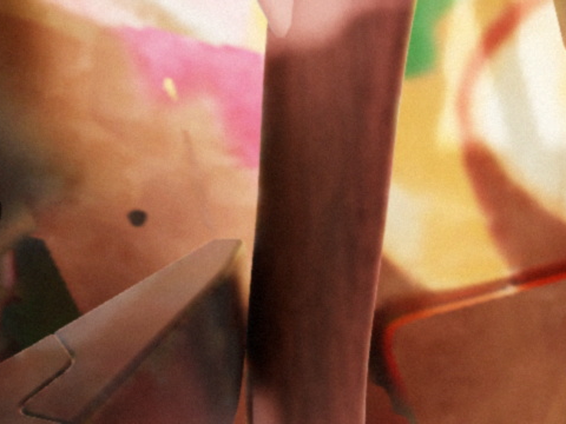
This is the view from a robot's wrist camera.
Query: Does point (502, 10) lie closer than 4 centimetres to the tips of the claw? Answer yes or no.
Result: no
Query: Along the gripper's forward direction, how far do the fingertips have left to point (113, 4)? (Unit: centimeters)
Result: Along where the gripper points, the separation between its tips and point (113, 4) is 8.6 centimetres.
Query: Should you shift left or right to be lined up with point (113, 4)?
Result: Point (113, 4) lies to the gripper's left.
